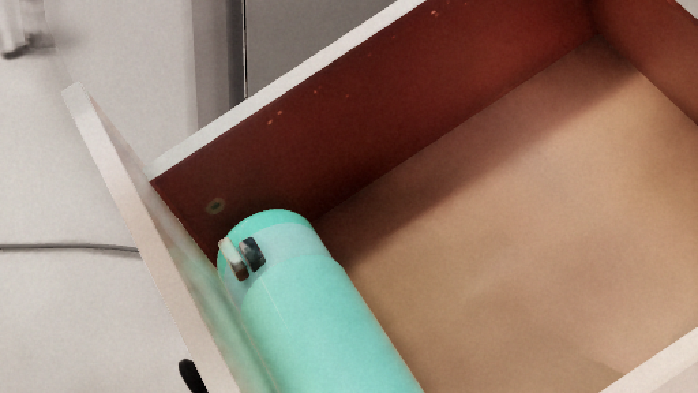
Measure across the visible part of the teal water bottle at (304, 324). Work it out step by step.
Actual size ≈ 6.3 cm
Opposite edges: (259, 355), (356, 290)
Apparent size = √((356 − 259)² + (355 − 290)²) = 117 px
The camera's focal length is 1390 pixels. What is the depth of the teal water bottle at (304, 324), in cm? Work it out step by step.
Depth = focal length × actual size / apparent size = 1390 × 6.3 / 117 = 74.8 cm
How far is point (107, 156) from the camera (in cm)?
72.5
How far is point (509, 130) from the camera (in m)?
0.842
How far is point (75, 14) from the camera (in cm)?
154.0
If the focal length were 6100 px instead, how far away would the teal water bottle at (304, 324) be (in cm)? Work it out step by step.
Depth = focal length × actual size / apparent size = 6100 × 6.3 / 117 = 328.5 cm
